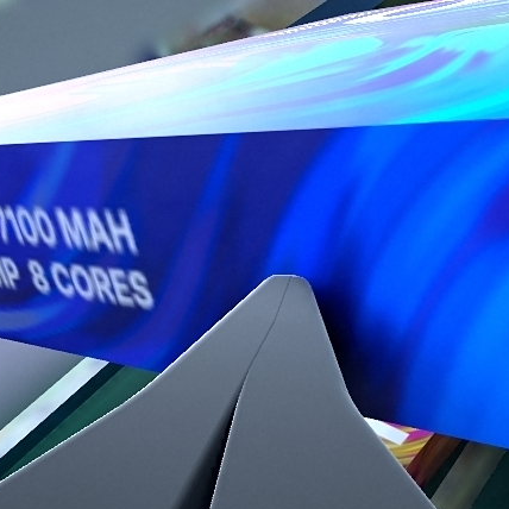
Input: Does point 79,350 lie closer than 0.071 metres to the tips of the claw? Answer yes or no.
Output: yes
Input: For the fingertips, which is closer: point 473,66 or point 370,43?
Output: Point 473,66 is the closer one.
